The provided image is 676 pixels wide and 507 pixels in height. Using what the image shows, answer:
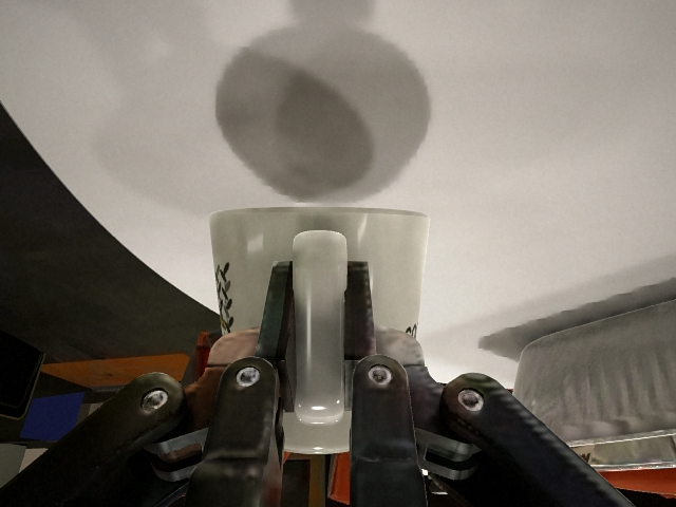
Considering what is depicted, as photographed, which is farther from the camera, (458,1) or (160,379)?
(458,1)

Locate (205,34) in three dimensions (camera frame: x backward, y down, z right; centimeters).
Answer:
(-16.8, -8.2, -4.9)

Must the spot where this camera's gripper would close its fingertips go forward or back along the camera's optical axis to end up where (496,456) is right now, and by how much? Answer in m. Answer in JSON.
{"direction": "back", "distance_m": 0.055}

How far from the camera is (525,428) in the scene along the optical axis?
85 mm

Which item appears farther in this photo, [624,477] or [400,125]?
[624,477]

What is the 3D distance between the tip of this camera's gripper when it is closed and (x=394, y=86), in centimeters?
9.7

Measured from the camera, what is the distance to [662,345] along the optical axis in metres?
0.348

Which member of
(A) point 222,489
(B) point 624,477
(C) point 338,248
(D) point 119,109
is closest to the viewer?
(A) point 222,489

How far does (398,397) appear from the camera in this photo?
0.091 meters

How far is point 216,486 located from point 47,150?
215mm

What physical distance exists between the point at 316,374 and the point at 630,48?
16.8 centimetres

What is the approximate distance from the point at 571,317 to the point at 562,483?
36.5cm

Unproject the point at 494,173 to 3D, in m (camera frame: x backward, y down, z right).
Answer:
(-0.235, -0.041, 0.082)

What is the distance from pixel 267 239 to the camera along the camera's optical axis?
0.155 meters

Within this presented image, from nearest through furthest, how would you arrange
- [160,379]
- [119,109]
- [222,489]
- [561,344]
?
[222,489] → [160,379] → [119,109] → [561,344]

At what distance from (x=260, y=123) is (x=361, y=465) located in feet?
0.545

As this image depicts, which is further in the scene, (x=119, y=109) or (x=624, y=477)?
(x=624, y=477)

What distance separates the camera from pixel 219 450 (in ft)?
0.268

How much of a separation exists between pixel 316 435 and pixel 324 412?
0.137 ft

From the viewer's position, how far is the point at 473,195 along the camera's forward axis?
251 millimetres

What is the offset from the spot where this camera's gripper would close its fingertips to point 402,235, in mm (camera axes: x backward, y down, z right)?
(-25, -16, 29)

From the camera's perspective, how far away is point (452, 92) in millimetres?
190

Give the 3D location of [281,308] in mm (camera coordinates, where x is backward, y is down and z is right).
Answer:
(-116, 14, -14)

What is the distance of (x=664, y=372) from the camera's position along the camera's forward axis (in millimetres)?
338

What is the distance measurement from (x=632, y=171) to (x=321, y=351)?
0.203 metres

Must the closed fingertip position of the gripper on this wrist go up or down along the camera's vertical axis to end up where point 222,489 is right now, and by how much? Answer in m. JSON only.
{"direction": "down", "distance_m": 0.028}

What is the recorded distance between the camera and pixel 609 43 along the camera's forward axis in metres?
0.170
